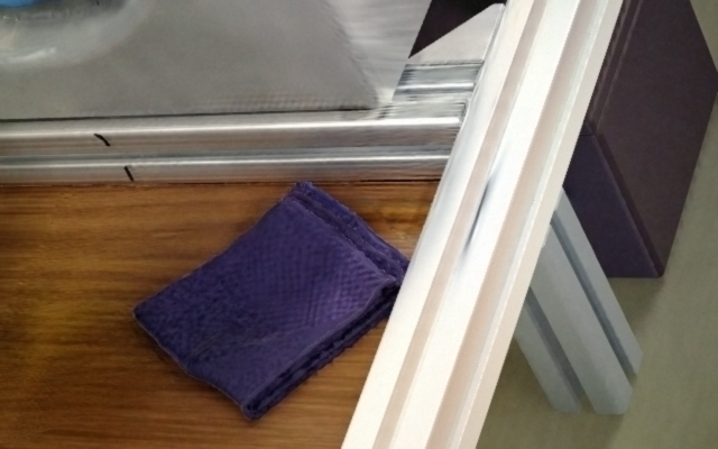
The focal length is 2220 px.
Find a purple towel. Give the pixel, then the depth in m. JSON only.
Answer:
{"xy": [248, 295], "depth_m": 1.041}

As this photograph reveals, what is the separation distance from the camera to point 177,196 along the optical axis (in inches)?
43.90

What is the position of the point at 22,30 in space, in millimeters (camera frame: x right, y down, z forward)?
(-168, -97, 1111)

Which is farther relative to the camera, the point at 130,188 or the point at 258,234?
the point at 130,188

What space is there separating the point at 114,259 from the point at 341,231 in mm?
129

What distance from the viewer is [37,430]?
41.09 inches

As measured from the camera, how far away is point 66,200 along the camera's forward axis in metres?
1.147

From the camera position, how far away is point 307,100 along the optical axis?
3.450 feet

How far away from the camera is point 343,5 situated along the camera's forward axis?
100.0cm

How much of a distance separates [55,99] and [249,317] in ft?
0.556

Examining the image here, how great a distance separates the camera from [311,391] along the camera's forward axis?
99.3 centimetres

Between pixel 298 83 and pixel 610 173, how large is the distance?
0.159m

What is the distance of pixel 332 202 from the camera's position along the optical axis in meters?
1.055

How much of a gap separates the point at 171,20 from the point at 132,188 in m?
0.126

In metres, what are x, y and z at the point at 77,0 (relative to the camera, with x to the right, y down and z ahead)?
(-0.138, -0.110, 1.094)

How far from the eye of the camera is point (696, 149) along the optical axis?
3.839 ft

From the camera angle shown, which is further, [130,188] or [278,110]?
[130,188]
